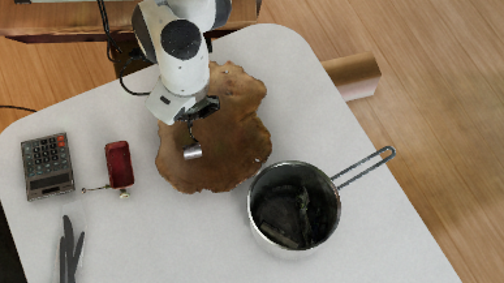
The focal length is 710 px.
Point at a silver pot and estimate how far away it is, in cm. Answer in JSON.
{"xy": [276, 191], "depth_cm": 144.8}
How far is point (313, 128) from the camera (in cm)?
151.6
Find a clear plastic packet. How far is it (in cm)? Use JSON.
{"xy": [73, 232], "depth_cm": 141.8}
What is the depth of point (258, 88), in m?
1.514
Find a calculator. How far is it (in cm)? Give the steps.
Pixel: (55, 176)
Edge pixels: (24, 170), (71, 163)
Size in the image = sqrt((71 - 24)**2 + (170 - 163)**2) = 48 px
Real size ~ 9.7 cm
Depth = focal length * real size / size in the image = 710 * 9.7 / 48 = 143.5 cm
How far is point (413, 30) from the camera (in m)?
2.480
